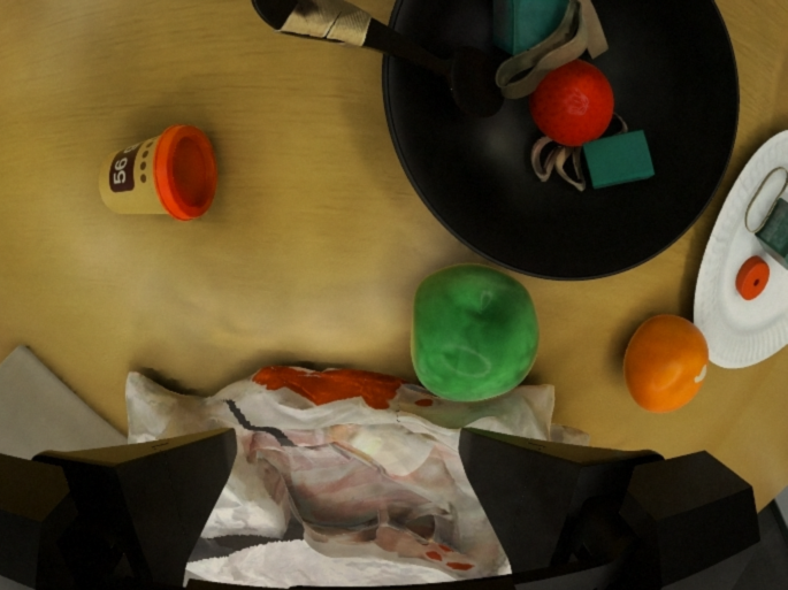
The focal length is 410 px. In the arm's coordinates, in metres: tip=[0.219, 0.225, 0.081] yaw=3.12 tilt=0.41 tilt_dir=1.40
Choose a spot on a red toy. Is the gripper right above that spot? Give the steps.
Red toy: at (574, 119)
Where the gripper would land: (360, 267)
Offset right in the image ≈ 0.096 m
Offset up in the image ≈ 0.108 m
Image right, in the arm's axes = (cos(yaw), sin(yaw)) = (cos(3.12), sin(3.12)) = (-1.000, 0.022)
Image up, in the arm's axes = (-sin(yaw), cos(yaw)) = (-0.022, -1.000)
Move = offset right × image right + offset up × image up = 0.096 × (-1.000, 0.022) + 0.108 × (-0.022, -1.000) = (-0.098, -0.106) m
Goal = tip + move = (0.219, 0.225) + (-0.098, -0.106) = (0.121, 0.119) m
Distance to move = √((-0.098)² + (-0.106)²) = 0.144 m
Lined up (within 0.02 m)? 0.144 ≥ 0.02, so no
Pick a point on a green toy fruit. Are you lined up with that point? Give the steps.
Green toy fruit: at (472, 349)
Where the gripper would land: (360, 267)
Offset right in the image ≈ 0.057 m
Offset up in the image ≈ -0.002 m
Image right, in the arm's axes = (cos(yaw), sin(yaw)) = (cos(3.12), sin(3.12)) = (-1.000, 0.022)
Image up, in the arm's axes = (-sin(yaw), cos(yaw)) = (-0.022, -1.000)
Move = offset right × image right + offset up × image up = 0.057 × (-1.000, 0.022) + (-0.002) × (-0.022, -1.000) = (-0.057, 0.003) m
Goal = tip + move = (0.219, 0.225) + (-0.057, 0.003) = (0.162, 0.228) m
Distance to move = √((-0.057)² + 0.003²) = 0.057 m
Lined up (within 0.02 m)? 0.057 ≥ 0.02, so no
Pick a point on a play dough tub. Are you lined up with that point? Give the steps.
Play dough tub: at (129, 183)
Where the gripper would land: (360, 267)
Offset right in the image ≈ -0.118 m
Offset up in the image ≈ 0.072 m
Image right, in the arm's axes = (cos(yaw), sin(yaw)) = (cos(3.12), sin(3.12)) = (-1.000, 0.022)
Image up, in the arm's axes = (-sin(yaw), cos(yaw)) = (-0.022, -1.000)
Move = offset right × image right + offset up × image up = -0.118 × (-1.000, 0.022) + 0.072 × (-0.022, -1.000) = (0.116, -0.075) m
Goal = tip + move = (0.219, 0.225) + (0.116, -0.075) = (0.335, 0.150) m
Distance to move = √(0.116² + (-0.075)²) = 0.138 m
Lined up (within 0.02 m)? 0.138 ≥ 0.02, so no
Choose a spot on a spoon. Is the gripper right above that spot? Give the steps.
Spoon: at (463, 77)
Where the gripper would land: (360, 267)
Offset right in the image ≈ 0.046 m
Offset up in the image ≈ 0.118 m
Image right, in the arm's axes = (cos(yaw), sin(yaw)) = (cos(3.12), sin(3.12)) = (-1.000, 0.022)
Image up, in the arm's axes = (-sin(yaw), cos(yaw)) = (-0.022, -1.000)
Move = offset right × image right + offset up × image up = 0.046 × (-1.000, 0.022) + 0.118 × (-0.022, -1.000) = (-0.049, -0.117) m
Goal = tip + move = (0.219, 0.225) + (-0.049, -0.117) = (0.170, 0.108) m
Distance to move = √((-0.049)² + (-0.117)²) = 0.127 m
Lined up (within 0.02 m)? 0.127 ≥ 0.02, so no
